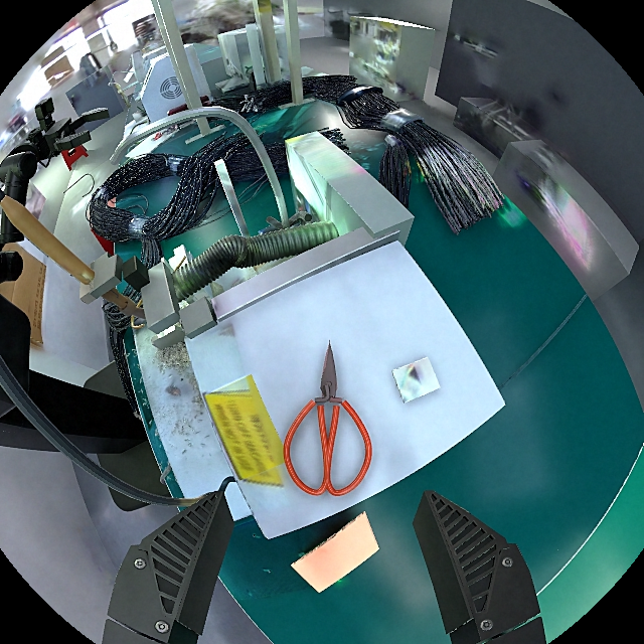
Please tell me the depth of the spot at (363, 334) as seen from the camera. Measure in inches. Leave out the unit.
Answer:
8.9
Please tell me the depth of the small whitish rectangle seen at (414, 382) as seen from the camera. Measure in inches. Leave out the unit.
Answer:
8.1
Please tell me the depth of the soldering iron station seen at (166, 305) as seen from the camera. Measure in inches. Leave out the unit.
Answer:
8.8
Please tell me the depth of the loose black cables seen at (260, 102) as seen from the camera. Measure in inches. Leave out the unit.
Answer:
26.7
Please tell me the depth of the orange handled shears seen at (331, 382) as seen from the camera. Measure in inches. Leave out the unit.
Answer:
8.0
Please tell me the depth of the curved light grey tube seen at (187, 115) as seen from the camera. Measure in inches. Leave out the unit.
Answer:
5.6
